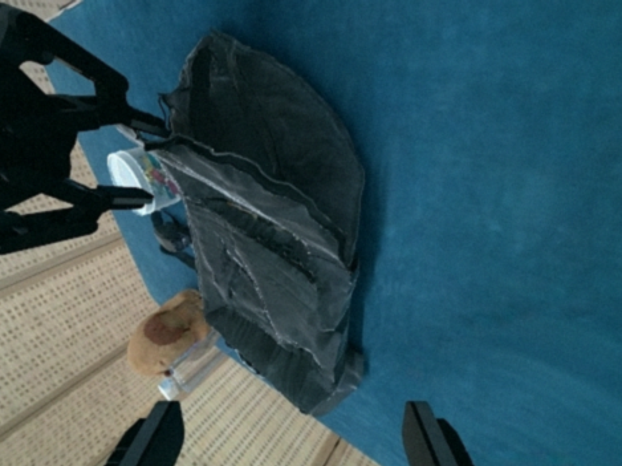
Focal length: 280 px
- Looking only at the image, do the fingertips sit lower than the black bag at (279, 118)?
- Yes.
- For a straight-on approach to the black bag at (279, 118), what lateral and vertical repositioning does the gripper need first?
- Roughly 19 millimetres left and 121 millimetres up.
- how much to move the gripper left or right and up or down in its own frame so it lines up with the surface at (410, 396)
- The alignment correction needed for the surface at (410, 396) in the gripper's frame is 137 millimetres right and 206 millimetres down.
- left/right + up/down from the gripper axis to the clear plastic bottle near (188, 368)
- In gripper coordinates, pointing the fingers straight at the clear plastic bottle near (188, 368) calls for a shift of 194 millimetres left and 257 millimetres down.
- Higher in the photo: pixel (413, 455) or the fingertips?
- In the photo, the fingertips appear higher than pixel (413, 455).
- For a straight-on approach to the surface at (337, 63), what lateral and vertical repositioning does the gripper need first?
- Roughly 30 millimetres right and 162 millimetres up.
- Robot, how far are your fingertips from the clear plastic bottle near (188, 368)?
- The clear plastic bottle near (188, 368) is 438 millimetres away.
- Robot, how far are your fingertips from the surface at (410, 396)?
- Around 315 millimetres to the surface at (410, 396).
